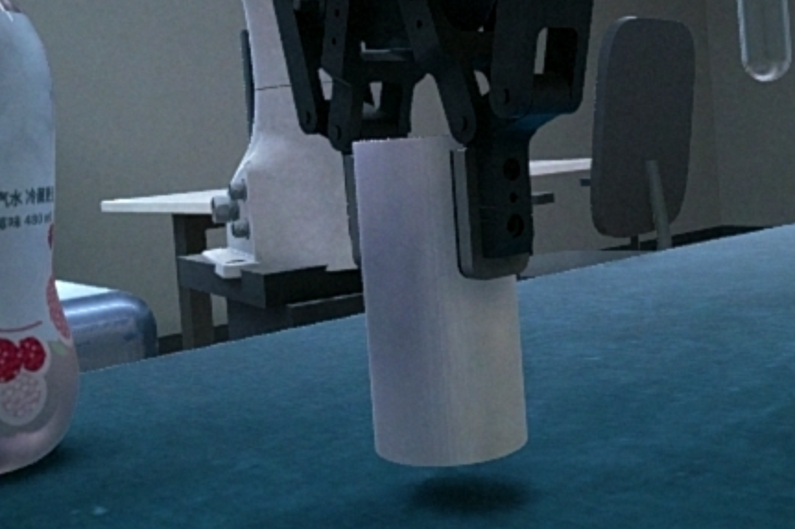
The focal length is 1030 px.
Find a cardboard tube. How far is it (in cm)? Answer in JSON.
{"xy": [425, 397], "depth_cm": 29.7}
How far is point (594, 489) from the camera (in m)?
0.314
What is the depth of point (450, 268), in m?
0.295
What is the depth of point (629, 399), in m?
0.412
